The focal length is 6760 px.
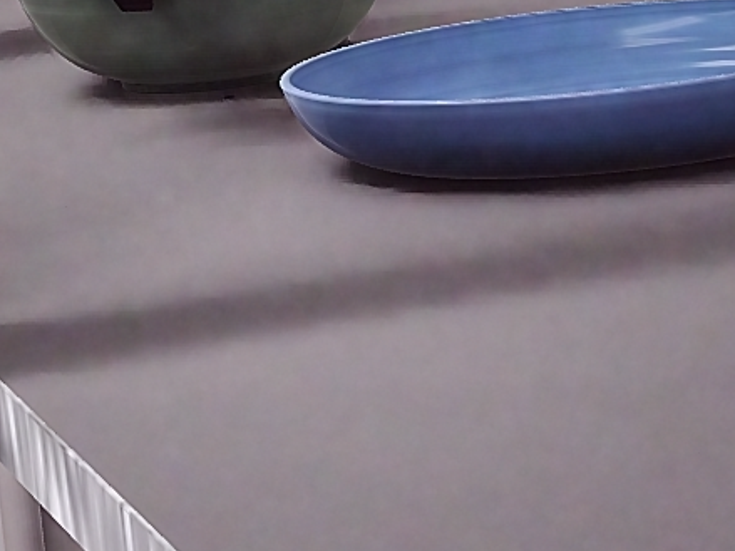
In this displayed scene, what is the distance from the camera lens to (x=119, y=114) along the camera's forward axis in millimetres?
2193

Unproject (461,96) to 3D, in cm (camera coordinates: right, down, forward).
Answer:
(2.9, -5.5, 208.8)

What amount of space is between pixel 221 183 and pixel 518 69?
0.419 ft

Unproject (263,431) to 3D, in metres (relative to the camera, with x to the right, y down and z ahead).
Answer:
(-0.025, 0.037, 1.614)

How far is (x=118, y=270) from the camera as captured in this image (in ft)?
6.157

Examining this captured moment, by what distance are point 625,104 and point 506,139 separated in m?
0.037

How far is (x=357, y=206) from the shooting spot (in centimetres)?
194.7

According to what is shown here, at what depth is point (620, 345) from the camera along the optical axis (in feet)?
5.508

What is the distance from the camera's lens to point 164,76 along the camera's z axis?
2217mm

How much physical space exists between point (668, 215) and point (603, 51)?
0.787ft

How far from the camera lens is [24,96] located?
7.421 feet

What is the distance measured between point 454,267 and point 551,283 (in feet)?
0.164

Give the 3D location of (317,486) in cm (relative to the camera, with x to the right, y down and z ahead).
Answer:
(-1.1, 4.8, 153.9)

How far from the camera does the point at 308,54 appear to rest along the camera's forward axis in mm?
2226

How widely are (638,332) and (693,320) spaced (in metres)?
0.017

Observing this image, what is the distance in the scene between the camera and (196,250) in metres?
1.898

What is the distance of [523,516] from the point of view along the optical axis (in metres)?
1.482

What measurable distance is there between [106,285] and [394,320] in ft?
0.428
